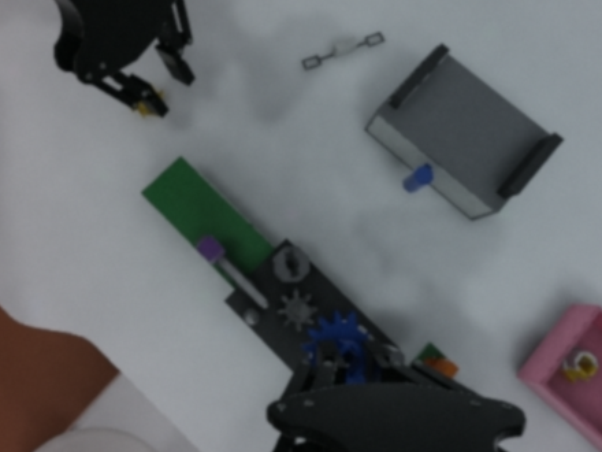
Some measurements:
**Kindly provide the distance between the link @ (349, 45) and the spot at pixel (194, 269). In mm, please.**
approx 227mm

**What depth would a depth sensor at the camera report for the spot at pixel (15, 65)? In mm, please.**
The spot at pixel (15, 65) sits about 294mm away.

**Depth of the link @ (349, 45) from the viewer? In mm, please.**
Close to 319mm.

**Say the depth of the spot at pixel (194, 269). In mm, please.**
About 283mm.

